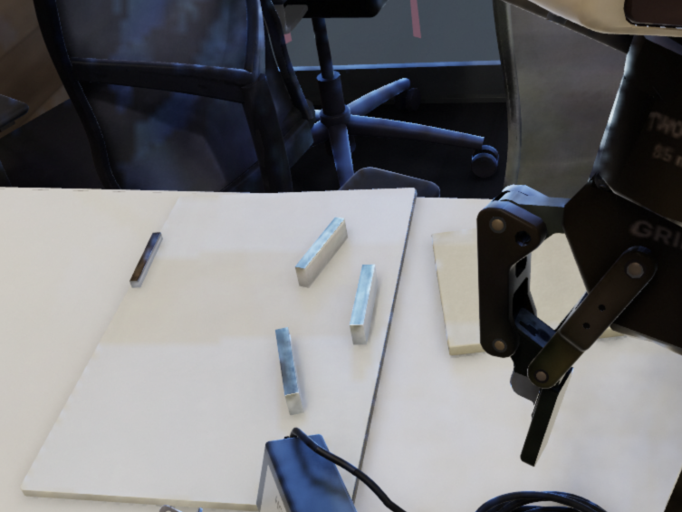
Give me the range from the camera to the metal bar at (356, 323). Give it in mm.
537 millimetres

Give me the range from the camera to the point at (264, 163). Give it in mm.
1290 millimetres

Give me the range from the camera to the point at (627, 139). Give it in mm.
273 millimetres

Give me the range from the camera to the point at (208, 348). Give it in mm.
565 millimetres

Give me the range from the camera to the point at (396, 167). Give it in mm.
2164 millimetres

Give me the range from the camera to the point at (534, 82). Give it in mm.
811 millimetres

From the camera's point of view, is the point at (296, 183) or the point at (125, 42) farther away?
the point at (296, 183)

Straight-line distance, the point at (125, 42) to the metal bar at (356, 323), in mm?
784 millimetres

